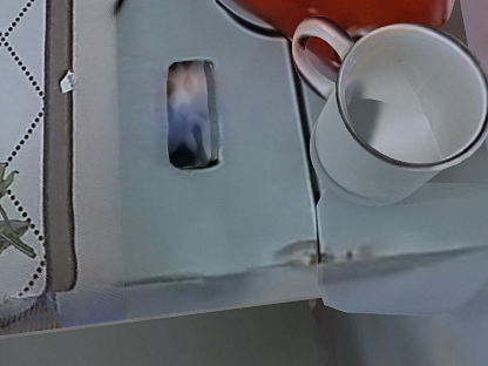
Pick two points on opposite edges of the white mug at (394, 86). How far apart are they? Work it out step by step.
True size ~ 10.3 cm
Endpoints: (384, 27), (414, 191)
Apparent size = sqrt((414 - 384)**2 + (191 - 27)**2) = 167 px
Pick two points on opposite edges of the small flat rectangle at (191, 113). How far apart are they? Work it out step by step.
True size ~ 3.2 cm
Endpoints: (166, 114), (209, 113)
Apparent size = sqrt((209 - 166)**2 + (114 - 113)**2) = 43 px
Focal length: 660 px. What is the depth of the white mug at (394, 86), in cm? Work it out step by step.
Depth = focal length * true size / apparent size = 660 * 10.3 / 167 = 40.7 cm
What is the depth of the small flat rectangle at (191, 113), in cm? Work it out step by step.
Depth = focal length * true size / apparent size = 660 * 3.2 / 43 = 49.1 cm
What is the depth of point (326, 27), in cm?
39.1
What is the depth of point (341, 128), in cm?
38.8
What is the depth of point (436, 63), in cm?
41.0
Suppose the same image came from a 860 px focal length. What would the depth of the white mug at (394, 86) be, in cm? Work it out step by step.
Depth = focal length * true size / apparent size = 860 * 10.3 / 167 = 53.0 cm
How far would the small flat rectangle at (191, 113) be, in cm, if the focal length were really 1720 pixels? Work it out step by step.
Depth = focal length * true size / apparent size = 1720 * 3.2 / 43 = 128.0 cm
